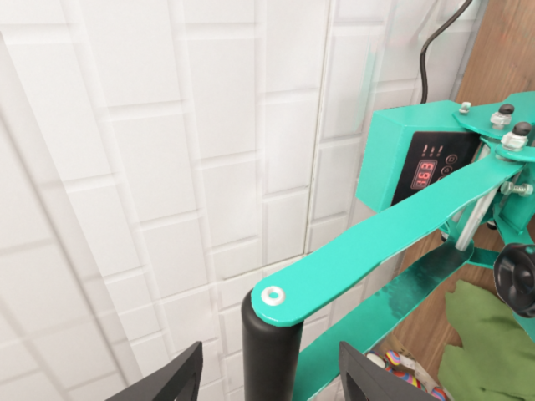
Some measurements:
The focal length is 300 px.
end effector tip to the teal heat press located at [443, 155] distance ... 0.258 m
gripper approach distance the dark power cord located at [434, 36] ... 0.287 m
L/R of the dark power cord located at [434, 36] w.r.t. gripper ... Right
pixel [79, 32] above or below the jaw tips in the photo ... Above
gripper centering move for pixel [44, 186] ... Left by 0.259 m, up by 0.047 m
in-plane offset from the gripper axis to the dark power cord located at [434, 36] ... Right by 0.209 m, up by 0.227 m
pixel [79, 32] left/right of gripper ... Left
